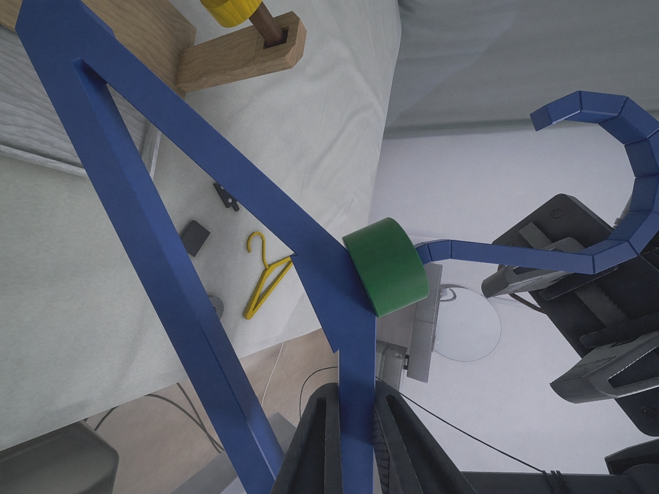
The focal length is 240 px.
Operator: Check: the yellow hanger @ [248, 316] lies to the left of the end effector?
Robot: yep
Operator: The yellow hanger @ [248, 316] — depth?
Robot: 444 mm
